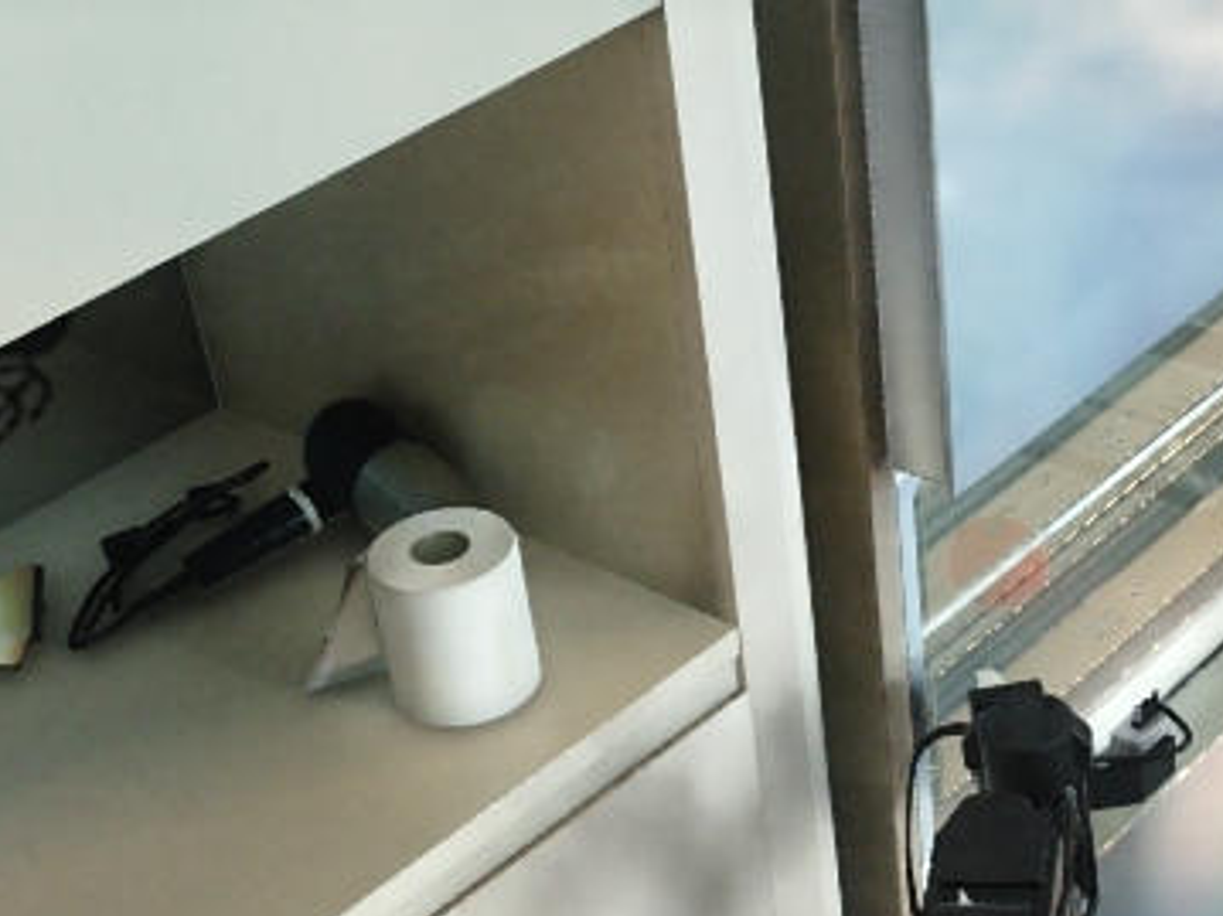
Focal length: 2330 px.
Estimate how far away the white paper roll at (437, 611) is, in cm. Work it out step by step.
Real size ≈ 13.1 cm
Opposite edges: (412, 718), (462, 507)
Size in pixels = √((462 − 412)² + (718 − 507)²) = 217 px
Distance from the camera = focal length × real size / size in pixels = 2330 × 13.1 / 217 = 140.7 cm
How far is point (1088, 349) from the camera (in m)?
1.441
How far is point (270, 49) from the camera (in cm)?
104.8
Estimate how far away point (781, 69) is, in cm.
131.3
